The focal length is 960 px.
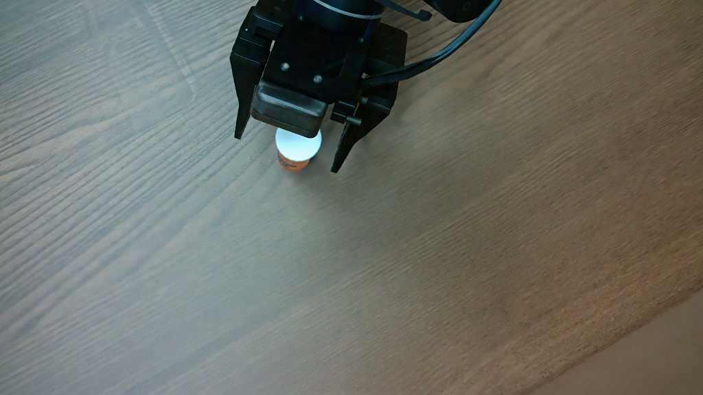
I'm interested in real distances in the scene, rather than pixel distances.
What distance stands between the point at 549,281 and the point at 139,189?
0.358m

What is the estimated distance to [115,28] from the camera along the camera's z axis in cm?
80.8

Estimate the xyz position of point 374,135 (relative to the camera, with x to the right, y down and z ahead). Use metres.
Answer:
(0.020, -0.053, 0.822)

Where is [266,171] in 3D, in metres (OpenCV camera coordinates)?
(-0.072, -0.022, 0.813)

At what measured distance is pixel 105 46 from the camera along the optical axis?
806 mm

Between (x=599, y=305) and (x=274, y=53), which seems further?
(x=599, y=305)

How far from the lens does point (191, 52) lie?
2.664 ft

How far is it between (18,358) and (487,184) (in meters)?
0.419

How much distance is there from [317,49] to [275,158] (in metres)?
0.248

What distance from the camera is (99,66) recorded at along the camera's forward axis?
0.805 metres

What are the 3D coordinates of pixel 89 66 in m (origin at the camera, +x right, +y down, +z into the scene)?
(-0.219, -0.110, 0.804)

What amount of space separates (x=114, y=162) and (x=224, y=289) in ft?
0.460

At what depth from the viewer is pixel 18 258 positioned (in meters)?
0.793

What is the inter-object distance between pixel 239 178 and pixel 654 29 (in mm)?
387

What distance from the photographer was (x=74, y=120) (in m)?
0.802

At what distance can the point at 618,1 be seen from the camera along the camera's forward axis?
845 mm

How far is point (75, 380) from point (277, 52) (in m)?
0.376

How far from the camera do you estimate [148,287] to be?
80.1 cm

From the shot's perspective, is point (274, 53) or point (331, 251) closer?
point (274, 53)

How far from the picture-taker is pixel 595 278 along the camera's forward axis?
83.4cm
